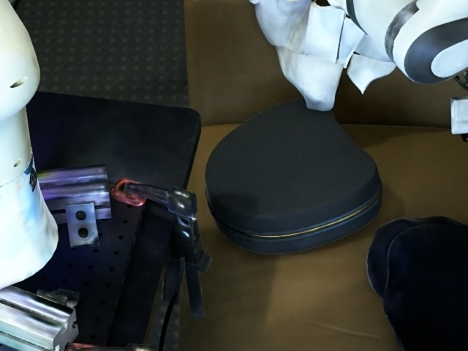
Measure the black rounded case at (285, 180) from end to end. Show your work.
Physical size ~ 22.9 cm
Opposite edges: (210, 212), (362, 149)
Size in pixels = sqrt((362 - 210)**2 + (212 - 149)**2) = 165 px
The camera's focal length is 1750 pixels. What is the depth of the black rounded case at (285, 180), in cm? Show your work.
Depth = focal length * physical size / size in pixels = 1750 * 22.9 / 165 = 242.9 cm
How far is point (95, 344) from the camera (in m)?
1.974
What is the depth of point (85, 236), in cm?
207.7
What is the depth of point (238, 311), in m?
2.377
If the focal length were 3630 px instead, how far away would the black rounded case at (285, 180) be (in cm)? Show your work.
Depth = focal length * physical size / size in pixels = 3630 * 22.9 / 165 = 503.8 cm
